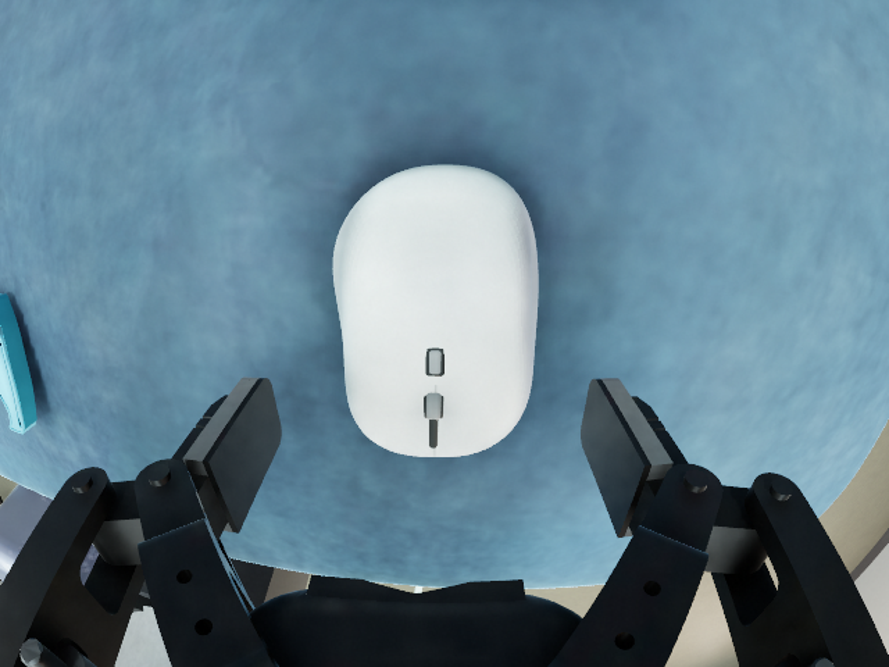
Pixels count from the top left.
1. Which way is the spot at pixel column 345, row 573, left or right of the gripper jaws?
left
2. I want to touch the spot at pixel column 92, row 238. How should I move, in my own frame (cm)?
left by 13.3 cm, up by 4.7 cm and forward by 2.9 cm
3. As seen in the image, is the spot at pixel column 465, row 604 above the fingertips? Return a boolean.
false
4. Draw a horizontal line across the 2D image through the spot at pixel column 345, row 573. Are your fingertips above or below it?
above
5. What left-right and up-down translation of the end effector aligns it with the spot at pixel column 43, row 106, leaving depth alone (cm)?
left by 15.4 cm and up by 10.5 cm
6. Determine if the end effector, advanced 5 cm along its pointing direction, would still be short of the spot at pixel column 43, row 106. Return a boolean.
false
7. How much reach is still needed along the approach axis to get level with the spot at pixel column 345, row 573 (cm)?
approximately 3.5 cm
